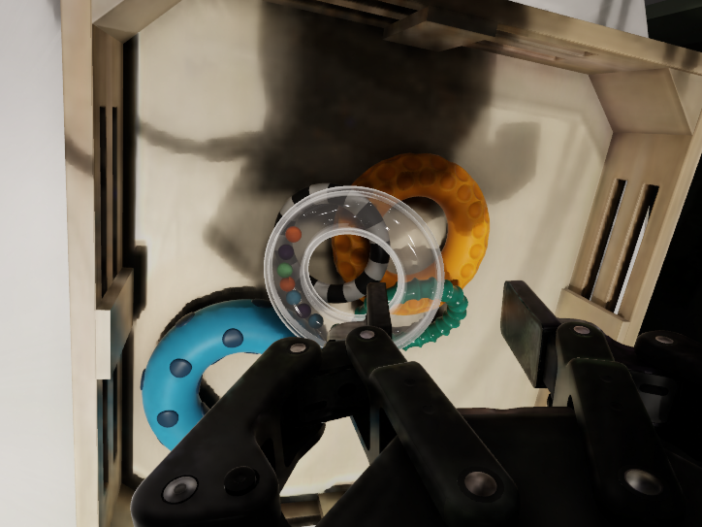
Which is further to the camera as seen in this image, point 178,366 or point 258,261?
point 258,261

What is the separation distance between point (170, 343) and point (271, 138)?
4.28 inches

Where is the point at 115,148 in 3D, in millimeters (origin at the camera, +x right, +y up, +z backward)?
(-100, 49, -196)

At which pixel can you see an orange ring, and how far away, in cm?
[456,191], 22.9 cm

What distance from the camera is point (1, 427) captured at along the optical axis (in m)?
0.23

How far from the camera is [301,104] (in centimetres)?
21.9

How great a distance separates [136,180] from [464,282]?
0.17 metres

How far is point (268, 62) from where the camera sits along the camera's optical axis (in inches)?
8.27

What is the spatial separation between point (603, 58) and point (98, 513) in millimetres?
307

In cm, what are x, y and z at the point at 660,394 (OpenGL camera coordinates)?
(7.8, -3.3, -11.5)

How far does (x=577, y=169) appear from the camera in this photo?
0.27 meters

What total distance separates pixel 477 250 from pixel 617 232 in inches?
3.47

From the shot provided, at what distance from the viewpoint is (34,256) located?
21.3 cm

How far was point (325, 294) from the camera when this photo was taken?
23.0 centimetres

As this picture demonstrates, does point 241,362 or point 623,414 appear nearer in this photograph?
point 623,414

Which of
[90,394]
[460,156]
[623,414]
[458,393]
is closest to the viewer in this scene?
[623,414]

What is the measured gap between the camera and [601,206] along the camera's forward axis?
27.5 cm

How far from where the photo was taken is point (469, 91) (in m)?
0.24
